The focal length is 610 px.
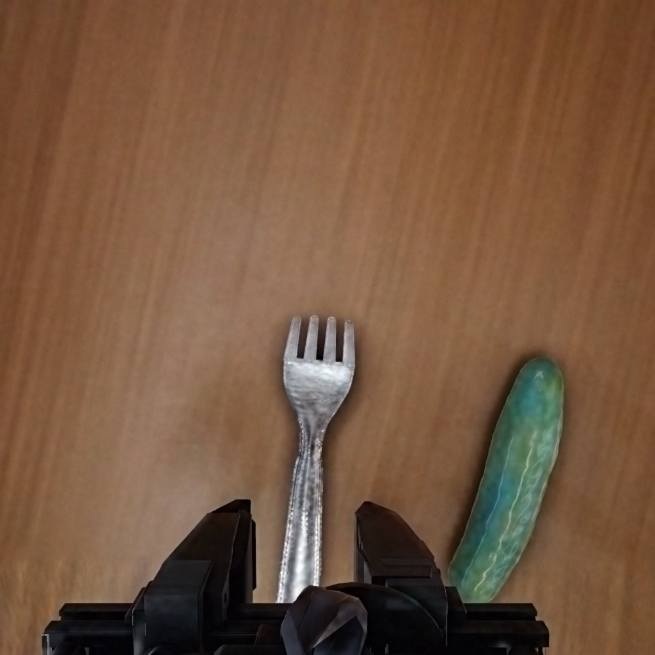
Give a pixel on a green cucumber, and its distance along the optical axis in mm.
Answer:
(516,506), 175 mm

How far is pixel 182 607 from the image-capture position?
0.381 feet

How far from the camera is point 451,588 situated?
131 mm

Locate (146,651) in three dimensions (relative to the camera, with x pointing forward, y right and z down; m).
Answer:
(0.117, -0.035, 0.062)

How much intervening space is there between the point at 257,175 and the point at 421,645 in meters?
0.135

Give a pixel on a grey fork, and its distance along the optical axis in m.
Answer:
(303,384), 0.184 m

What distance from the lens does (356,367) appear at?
0.191 m

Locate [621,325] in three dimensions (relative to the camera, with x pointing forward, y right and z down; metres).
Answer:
(0.190, 0.091, -0.001)

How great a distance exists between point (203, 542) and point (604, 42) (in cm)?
18.2

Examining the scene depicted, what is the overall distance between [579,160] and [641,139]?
0.78 inches

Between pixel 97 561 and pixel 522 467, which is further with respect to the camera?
pixel 97 561

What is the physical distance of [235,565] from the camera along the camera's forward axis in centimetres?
13.3

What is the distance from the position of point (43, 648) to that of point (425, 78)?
0.175 meters

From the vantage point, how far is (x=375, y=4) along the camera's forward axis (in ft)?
0.605

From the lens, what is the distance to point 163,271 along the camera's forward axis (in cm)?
19.0

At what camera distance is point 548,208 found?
0.188m

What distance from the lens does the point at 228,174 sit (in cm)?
18.8

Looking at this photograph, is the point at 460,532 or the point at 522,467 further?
the point at 460,532
